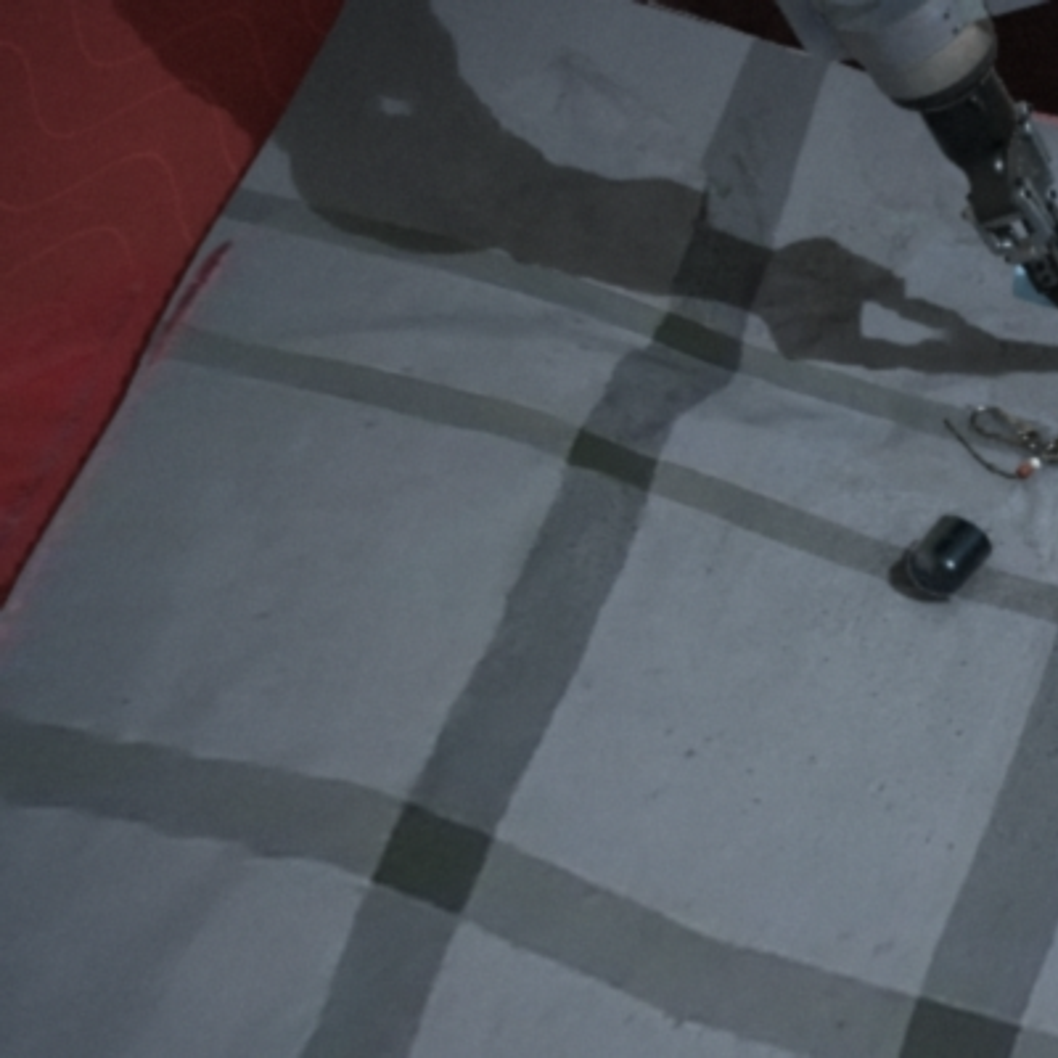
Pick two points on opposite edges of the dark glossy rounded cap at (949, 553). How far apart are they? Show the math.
Real size ≈ 4.9 cm
Endpoints: (920, 588), (975, 524)
Size in the image = sqrt((975 - 920)^2 + (588 - 524)^2) = 84 px
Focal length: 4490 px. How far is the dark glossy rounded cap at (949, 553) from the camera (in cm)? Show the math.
Distance = focal length * real size / size in the image = 4490 * 4.9 / 84 = 261.9 cm
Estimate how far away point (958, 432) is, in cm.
265.0
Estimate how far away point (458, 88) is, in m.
2.81
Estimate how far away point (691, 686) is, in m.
2.50
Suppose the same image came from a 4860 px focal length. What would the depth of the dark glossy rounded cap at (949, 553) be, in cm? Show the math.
Distance = focal length * real size / size in the image = 4860 * 4.9 / 84 = 283.5 cm
